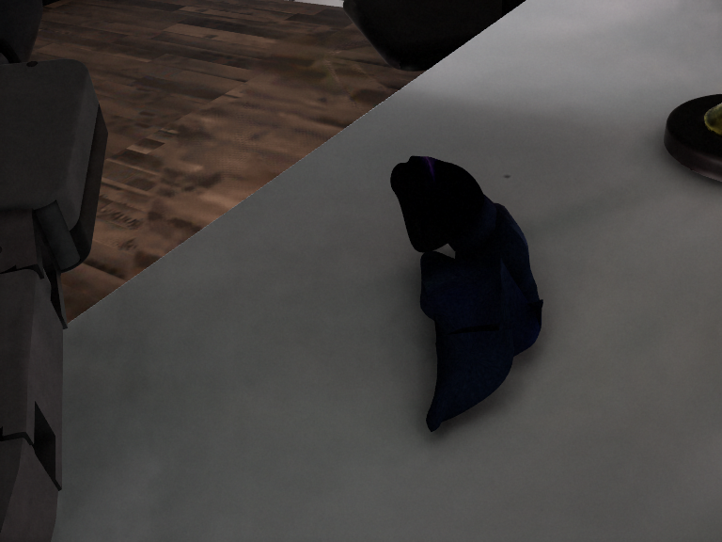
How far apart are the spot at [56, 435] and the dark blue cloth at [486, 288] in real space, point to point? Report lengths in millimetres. roughly 241 mm
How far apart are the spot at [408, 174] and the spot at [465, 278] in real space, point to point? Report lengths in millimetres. roughly 82 mm
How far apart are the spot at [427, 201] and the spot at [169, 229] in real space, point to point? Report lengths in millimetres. roughly 1644 mm
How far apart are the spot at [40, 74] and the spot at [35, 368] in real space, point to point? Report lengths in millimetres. roughly 176 mm
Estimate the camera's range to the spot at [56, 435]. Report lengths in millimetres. Looks like 265 mm.
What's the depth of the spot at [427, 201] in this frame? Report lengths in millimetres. Somewhere near 465 mm.
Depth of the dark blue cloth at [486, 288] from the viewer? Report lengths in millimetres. 424 mm from the camera.
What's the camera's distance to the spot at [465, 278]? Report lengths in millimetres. Roughly 448 mm.
